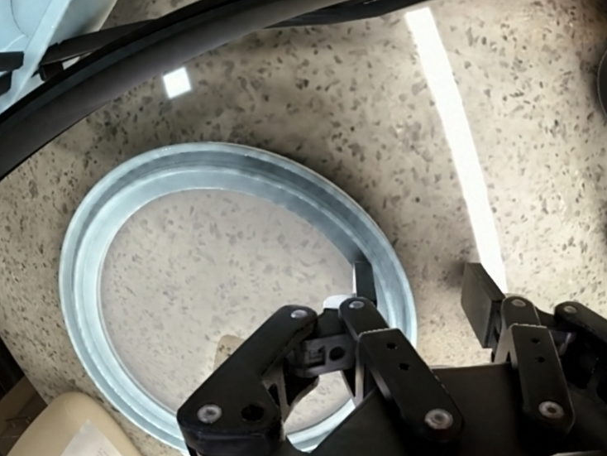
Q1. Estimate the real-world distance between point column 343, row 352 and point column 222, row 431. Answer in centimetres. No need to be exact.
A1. approximately 6 centimeters

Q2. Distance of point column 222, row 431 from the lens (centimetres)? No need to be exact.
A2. approximately 7 centimeters

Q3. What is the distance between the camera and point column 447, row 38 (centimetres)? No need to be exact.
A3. approximately 14 centimeters

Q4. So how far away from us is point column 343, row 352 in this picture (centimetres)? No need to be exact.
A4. approximately 12 centimeters

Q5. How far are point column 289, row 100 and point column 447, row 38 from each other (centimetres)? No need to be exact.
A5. approximately 7 centimeters

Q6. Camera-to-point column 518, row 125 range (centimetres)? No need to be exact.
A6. approximately 14 centimeters

